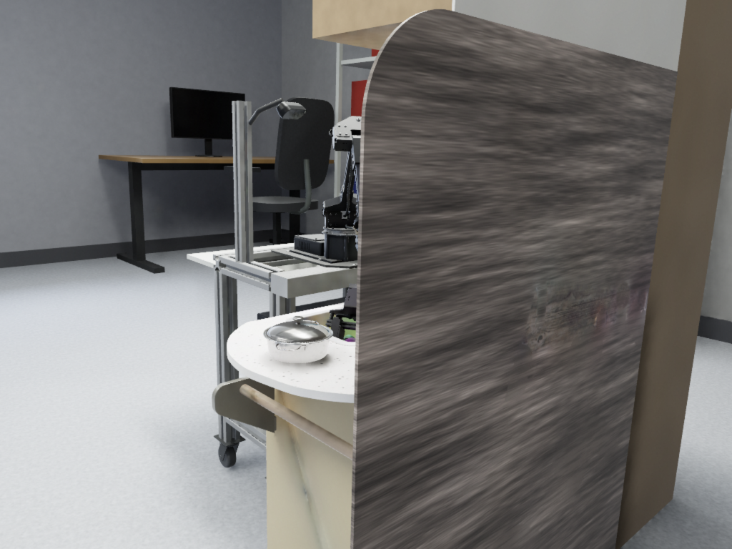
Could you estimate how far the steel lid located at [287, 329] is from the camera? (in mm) Approximately 824 mm.
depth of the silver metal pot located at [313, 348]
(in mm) Approximately 813 mm.
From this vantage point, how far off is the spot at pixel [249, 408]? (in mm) Approximately 1005 mm.
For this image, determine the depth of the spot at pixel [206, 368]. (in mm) Approximately 2257 mm.
